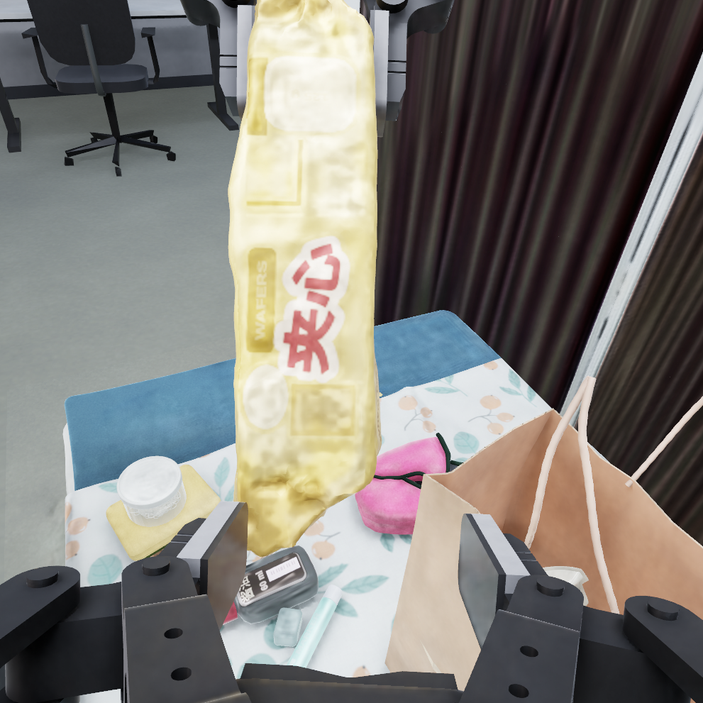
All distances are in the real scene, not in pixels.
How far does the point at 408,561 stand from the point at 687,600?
0.535 ft

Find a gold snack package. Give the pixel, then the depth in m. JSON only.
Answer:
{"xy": [323, 462], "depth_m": 0.169}

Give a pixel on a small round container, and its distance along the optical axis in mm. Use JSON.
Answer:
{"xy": [147, 519], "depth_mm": 531}

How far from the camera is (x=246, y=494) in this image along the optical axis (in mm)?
167

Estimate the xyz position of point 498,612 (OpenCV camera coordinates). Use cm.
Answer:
(2.3, 4.1, 8.3)

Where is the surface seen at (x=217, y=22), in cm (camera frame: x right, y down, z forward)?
(-5.1, -12.5, 21.1)

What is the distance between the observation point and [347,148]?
0.181 meters

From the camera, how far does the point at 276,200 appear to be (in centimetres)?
17.9

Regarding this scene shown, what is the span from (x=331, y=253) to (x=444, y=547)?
217 mm

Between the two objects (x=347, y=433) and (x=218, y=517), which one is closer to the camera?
(x=218, y=517)

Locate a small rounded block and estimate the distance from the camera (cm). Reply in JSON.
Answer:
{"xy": [283, 625], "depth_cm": 47.3}

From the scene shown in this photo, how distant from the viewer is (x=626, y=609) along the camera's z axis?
0.313ft

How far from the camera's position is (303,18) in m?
0.184

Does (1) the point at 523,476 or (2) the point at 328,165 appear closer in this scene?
(2) the point at 328,165

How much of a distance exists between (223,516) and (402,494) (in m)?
0.437

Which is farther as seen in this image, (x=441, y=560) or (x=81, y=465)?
(x=81, y=465)

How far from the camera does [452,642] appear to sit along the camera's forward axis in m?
0.339

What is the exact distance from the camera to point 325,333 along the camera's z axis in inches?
6.76

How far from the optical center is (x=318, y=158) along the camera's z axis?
0.180 m

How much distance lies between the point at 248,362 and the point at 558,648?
4.79 inches
